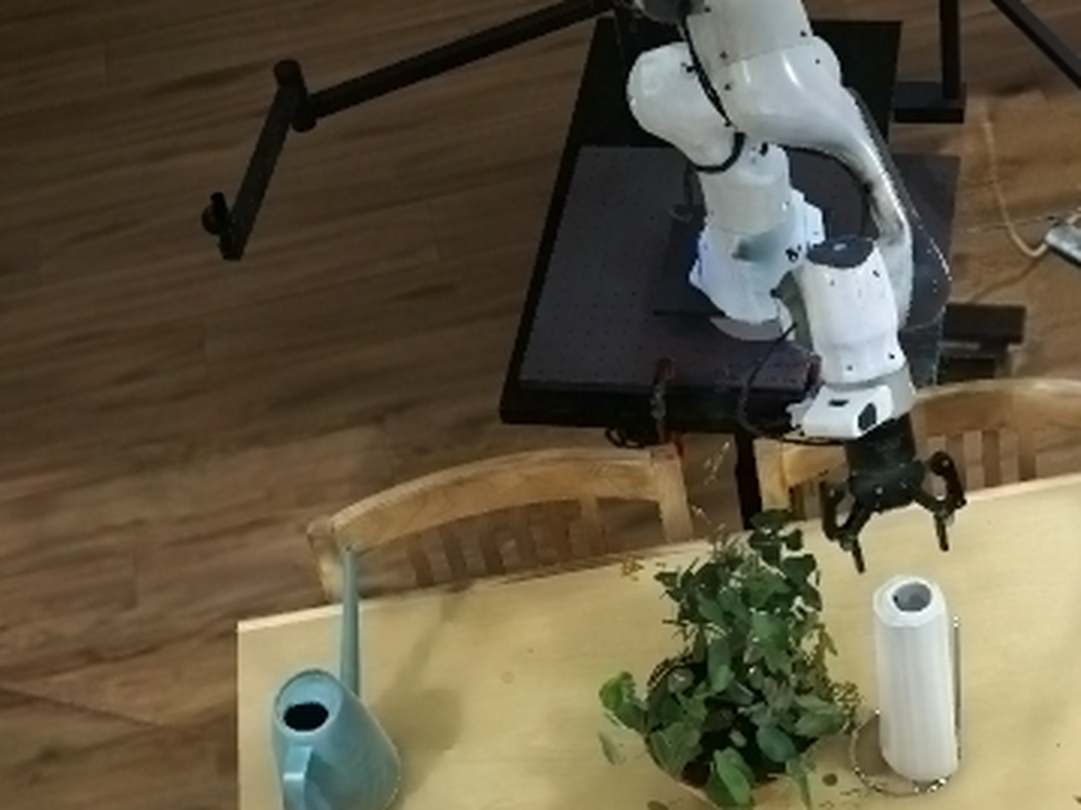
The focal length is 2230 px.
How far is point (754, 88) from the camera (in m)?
2.27
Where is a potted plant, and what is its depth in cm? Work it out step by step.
Location: (760, 721)
Opposite edges: (686, 571), (768, 800)
Apparent size = √((768 − 686)² + (800 − 571)²) = 243 px
True size ≈ 27.3 cm
Depth = focal length × true size / apparent size = 2230 × 27.3 / 243 = 250.5 cm
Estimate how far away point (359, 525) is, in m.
2.75
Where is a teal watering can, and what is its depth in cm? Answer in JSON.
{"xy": [332, 727], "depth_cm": 247.8}
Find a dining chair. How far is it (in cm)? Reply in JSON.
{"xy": [618, 468], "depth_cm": 276.4}
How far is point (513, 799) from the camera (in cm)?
259.1
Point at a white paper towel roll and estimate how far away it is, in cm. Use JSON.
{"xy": [925, 721], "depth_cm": 246.1}
